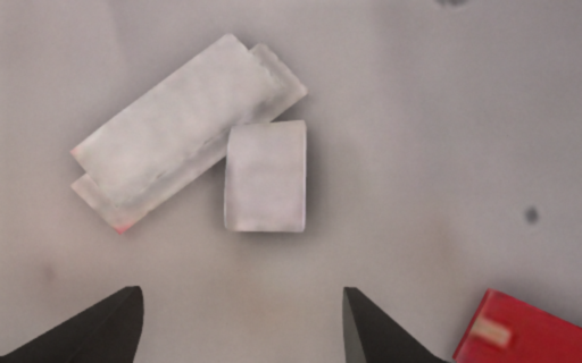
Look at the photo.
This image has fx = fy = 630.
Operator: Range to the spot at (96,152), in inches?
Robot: Close to 4.9 inches.
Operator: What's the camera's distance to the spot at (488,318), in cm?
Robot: 12.1 centimeters, roughly.
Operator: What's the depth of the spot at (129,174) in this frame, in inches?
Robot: 4.8 inches or so.
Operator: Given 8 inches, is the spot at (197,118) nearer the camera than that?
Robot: yes
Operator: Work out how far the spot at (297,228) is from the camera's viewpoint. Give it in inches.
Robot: Maybe 4.7 inches.
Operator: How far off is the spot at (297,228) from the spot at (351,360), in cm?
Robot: About 4.4 centimeters, straight-line.
